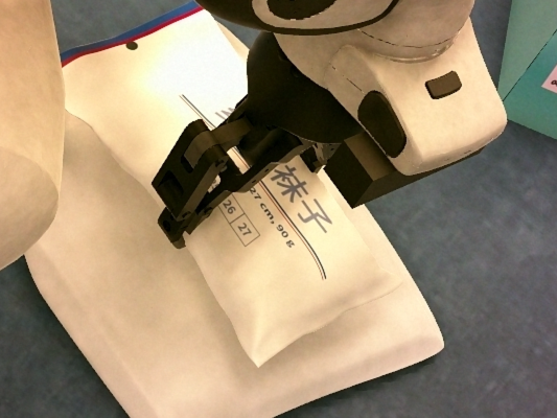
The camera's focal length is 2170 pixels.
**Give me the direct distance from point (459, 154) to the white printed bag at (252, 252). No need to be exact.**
~16cm

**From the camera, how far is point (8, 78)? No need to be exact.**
~75cm

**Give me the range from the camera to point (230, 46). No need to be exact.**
~124cm

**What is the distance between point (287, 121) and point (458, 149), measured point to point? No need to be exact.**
~9cm

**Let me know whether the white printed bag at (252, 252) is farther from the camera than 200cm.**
no

